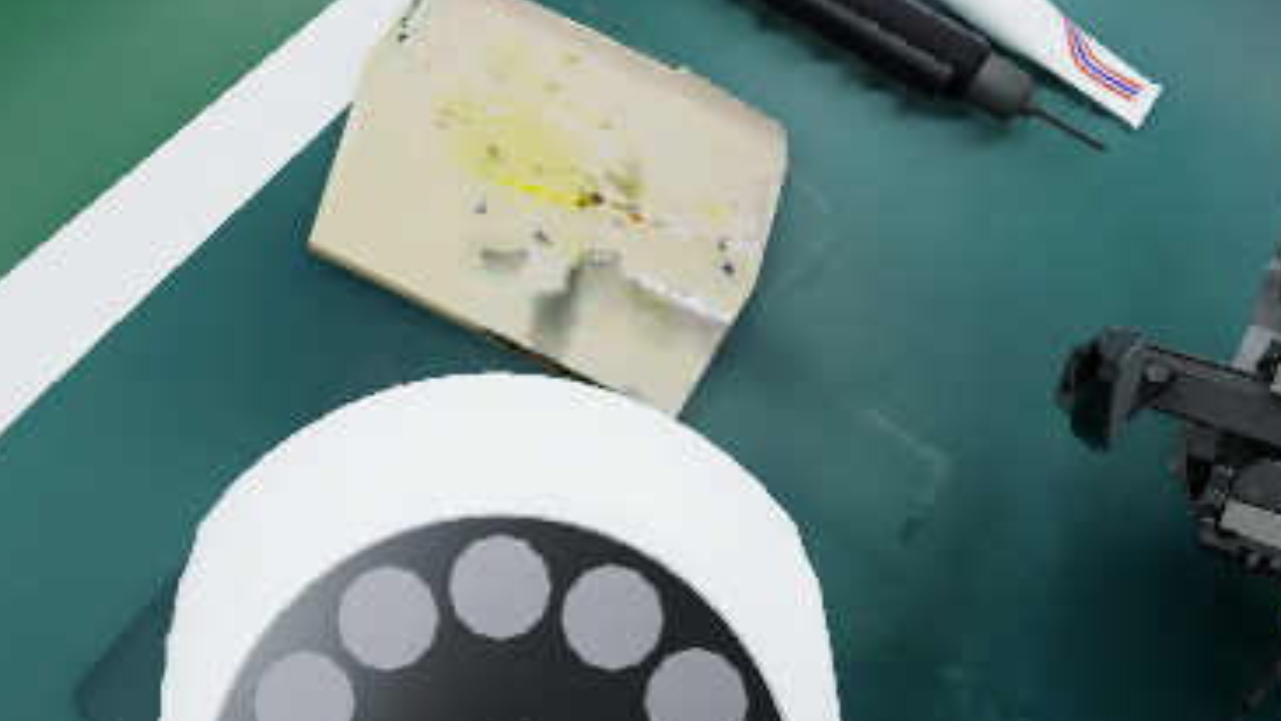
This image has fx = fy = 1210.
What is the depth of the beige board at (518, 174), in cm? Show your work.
Physical size ≈ 17.0 cm
Edge pixels: (353, 101), (755, 280)
Size in the image = √((755 − 353)² + (280 − 101)²) = 440 px
Depth = focal length × physical size / size in the image = 1210 × 17.0 / 440 = 46.8 cm
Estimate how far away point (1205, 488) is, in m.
0.324
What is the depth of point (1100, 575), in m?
0.415
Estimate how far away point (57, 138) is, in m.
0.439
